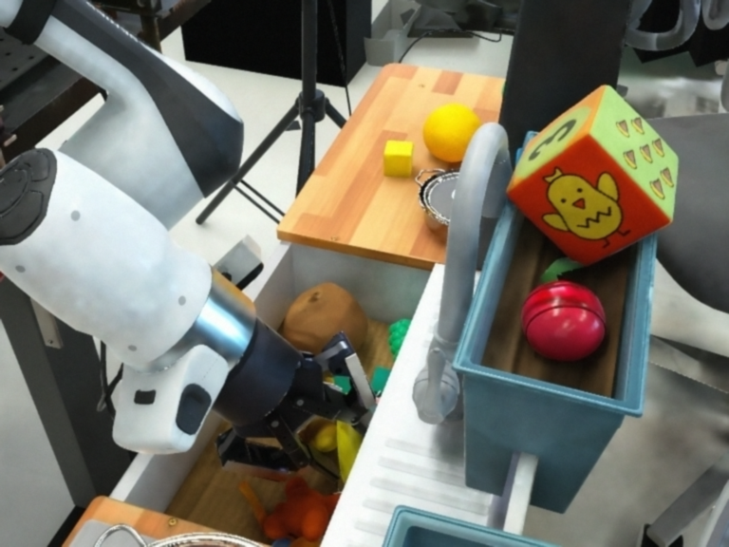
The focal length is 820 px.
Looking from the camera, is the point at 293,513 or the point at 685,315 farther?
the point at 685,315

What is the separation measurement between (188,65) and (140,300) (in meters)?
2.009

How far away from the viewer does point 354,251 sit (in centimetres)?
80.2

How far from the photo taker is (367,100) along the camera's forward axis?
1024 mm

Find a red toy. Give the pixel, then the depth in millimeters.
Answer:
(574, 309), 490 millimeters

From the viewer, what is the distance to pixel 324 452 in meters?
0.724

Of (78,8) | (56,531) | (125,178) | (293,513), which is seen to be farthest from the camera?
(56,531)

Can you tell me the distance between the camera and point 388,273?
0.809m

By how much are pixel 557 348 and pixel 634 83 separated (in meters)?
2.021

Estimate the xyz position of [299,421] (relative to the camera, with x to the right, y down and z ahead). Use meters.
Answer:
(-0.051, 0.115, 0.641)

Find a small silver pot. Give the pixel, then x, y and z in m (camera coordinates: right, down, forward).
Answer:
(432, 224), at (0.066, -0.047, 0.799)

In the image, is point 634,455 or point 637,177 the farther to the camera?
point 634,455

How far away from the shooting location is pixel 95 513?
56.8cm

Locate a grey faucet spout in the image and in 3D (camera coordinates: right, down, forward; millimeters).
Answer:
(481,171), at (74, -65, 521)

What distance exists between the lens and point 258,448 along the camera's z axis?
0.669 metres

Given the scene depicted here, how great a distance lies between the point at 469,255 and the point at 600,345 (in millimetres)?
100

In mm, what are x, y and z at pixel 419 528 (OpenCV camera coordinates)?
(25, 116, 374)

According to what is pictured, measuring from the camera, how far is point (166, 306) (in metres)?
0.518

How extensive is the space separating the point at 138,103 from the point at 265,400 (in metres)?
0.221

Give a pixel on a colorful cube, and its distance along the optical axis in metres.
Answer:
(605, 197), 0.523 metres

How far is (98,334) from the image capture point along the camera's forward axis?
519 mm

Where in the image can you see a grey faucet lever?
[432,401]

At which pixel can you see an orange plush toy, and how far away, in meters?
(305, 505), 0.637 meters
